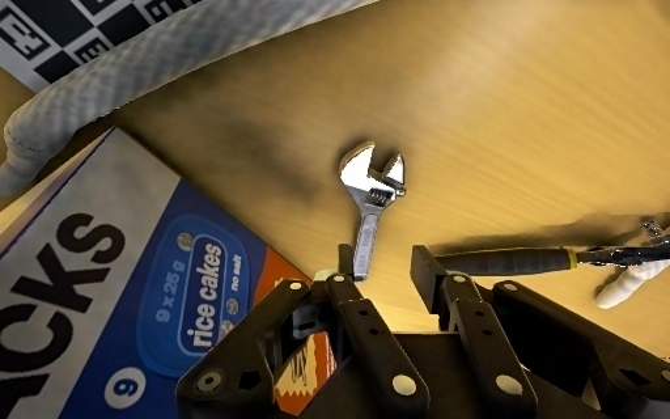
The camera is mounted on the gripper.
Comparing pixel (429, 301) and the white flexible tube at (155, 60), the more distant object is pixel (429, 301).
Measured in 3D, the distance from the white flexible tube at (155, 60) to pixel (140, 80) is 1.2 centimetres.
From where the picture was taken, pixel (140, 80) is about 11.0 centimetres away.
A string stretched from pixel (461, 32) to pixel (588, 4) would measure 4.9 centimetres.
Pixel (666, 369) is at a depth of 7.7 centimetres.
The estimated depth of pixel (58, 211) from the camera is 10.9 centimetres.
A straight line from pixel (666, 369) to pixel (408, 396) would be 7.5 centimetres long.
